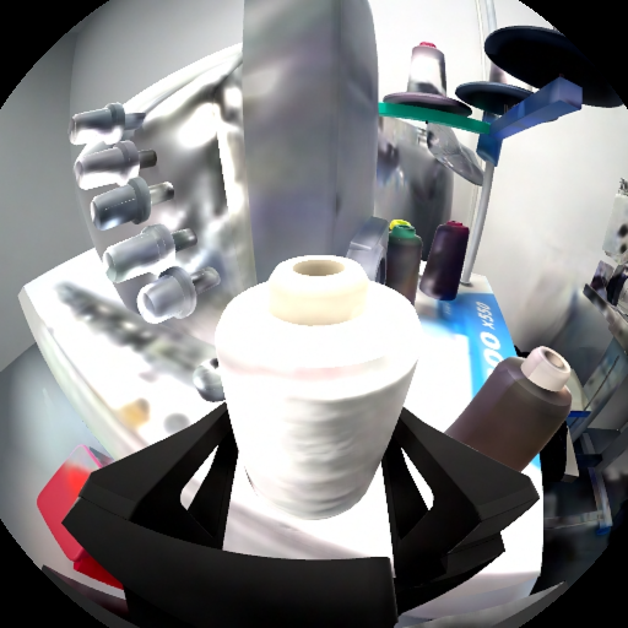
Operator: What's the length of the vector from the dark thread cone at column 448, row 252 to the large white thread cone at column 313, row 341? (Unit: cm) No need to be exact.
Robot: ~36 centimeters
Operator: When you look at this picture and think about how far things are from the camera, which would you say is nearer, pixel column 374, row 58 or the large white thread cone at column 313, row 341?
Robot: the large white thread cone at column 313, row 341
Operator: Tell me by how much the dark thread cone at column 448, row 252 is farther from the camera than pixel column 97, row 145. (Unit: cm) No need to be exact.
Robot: ~19 centimeters
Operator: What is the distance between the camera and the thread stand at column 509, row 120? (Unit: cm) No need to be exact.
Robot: ~19 centimeters
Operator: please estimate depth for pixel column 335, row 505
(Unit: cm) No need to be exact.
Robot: ~9 centimeters
